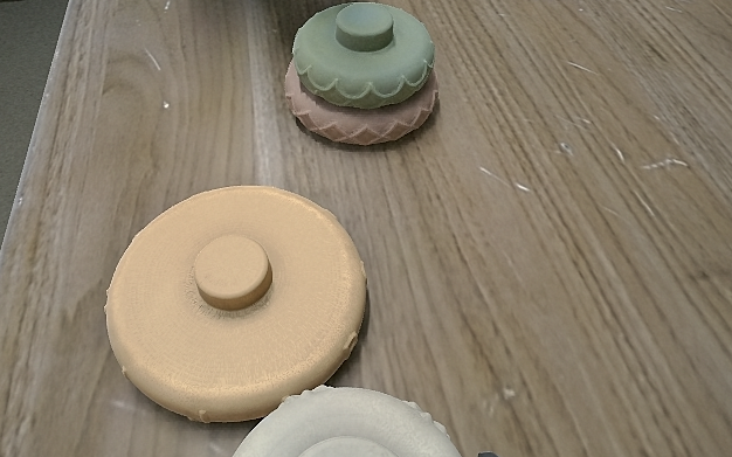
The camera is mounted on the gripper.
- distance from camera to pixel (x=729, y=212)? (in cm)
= 22.8
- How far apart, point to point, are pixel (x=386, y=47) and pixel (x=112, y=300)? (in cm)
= 15.5
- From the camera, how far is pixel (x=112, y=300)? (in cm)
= 17.1
